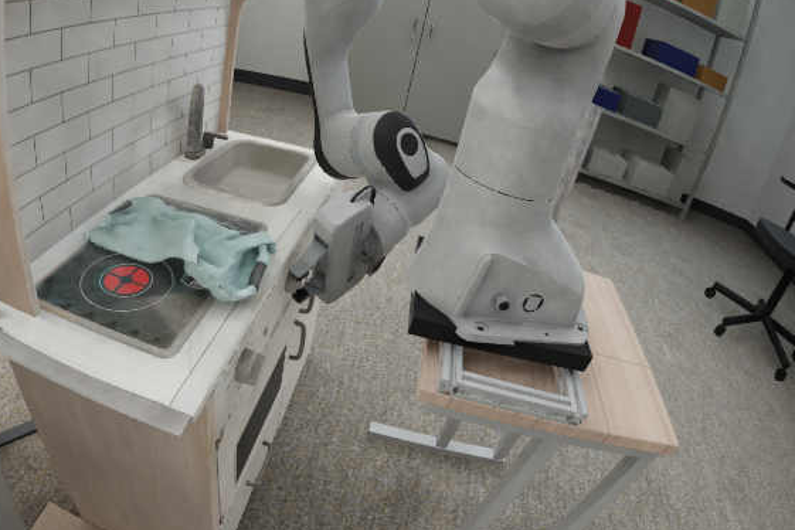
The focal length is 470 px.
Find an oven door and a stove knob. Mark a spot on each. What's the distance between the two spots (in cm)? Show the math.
Oven door: pixel (235, 441), depth: about 52.2 cm
Stove knob: pixel (254, 360), depth: about 46.5 cm
Difference across the image: about 12.4 cm
Depth difference = 52.2 - 46.5 = 5.7 cm
Total distance = sqrt(difference across the image^2 + depth difference^2) = sqrt(12.4^2 + 5.7^2) = 13.6 cm
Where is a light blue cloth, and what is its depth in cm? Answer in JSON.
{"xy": [238, 262], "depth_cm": 50.7}
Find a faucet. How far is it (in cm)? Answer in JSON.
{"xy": [194, 143], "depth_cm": 65.5}
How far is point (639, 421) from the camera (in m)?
0.430
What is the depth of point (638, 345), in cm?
55.9
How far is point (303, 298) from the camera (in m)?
0.627
